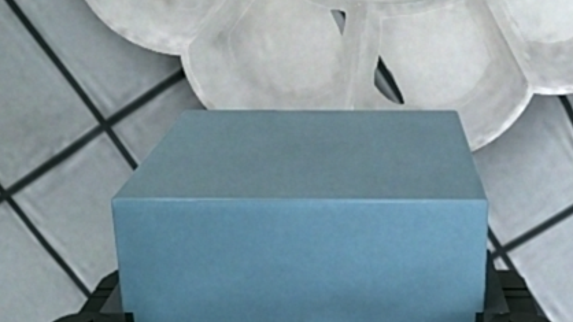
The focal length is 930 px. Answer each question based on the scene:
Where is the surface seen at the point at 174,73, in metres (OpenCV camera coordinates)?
(-0.031, -0.024, 0.269)

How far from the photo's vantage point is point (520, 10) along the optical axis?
0.253 m

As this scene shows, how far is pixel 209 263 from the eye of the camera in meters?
0.176

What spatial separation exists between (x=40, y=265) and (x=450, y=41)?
0.140 meters

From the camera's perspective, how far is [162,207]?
17.3 centimetres

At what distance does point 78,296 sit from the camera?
292 millimetres

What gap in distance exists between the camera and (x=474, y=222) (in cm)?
16.8

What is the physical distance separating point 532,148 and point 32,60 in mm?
145

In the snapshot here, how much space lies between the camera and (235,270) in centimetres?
17.6

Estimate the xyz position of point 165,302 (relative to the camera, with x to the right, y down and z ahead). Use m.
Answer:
(-0.023, 0.027, 0.179)

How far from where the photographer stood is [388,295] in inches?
6.85

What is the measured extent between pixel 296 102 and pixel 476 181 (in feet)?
0.316

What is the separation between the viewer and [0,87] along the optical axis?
0.274 meters

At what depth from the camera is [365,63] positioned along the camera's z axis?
258 mm

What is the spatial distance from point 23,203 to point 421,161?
0.460 ft

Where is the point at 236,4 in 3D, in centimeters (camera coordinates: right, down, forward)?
(-1.3, -4.2, 25.8)
